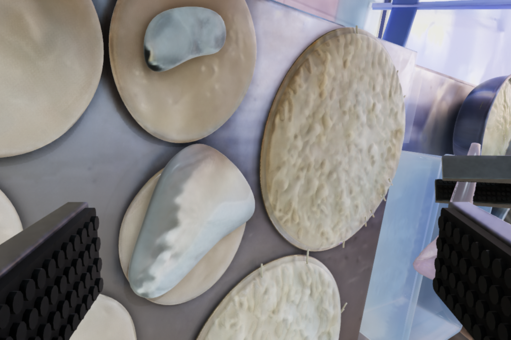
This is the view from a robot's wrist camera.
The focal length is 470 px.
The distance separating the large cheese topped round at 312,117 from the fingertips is 17 inches.
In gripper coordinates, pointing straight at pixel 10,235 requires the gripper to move down.
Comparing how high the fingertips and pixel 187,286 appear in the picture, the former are higher.
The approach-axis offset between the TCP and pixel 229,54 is 14 inches.
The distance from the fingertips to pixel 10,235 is 11 inches.
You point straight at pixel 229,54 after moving 1 inch to the left and 2 inches up.
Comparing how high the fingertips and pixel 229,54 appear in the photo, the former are lower.
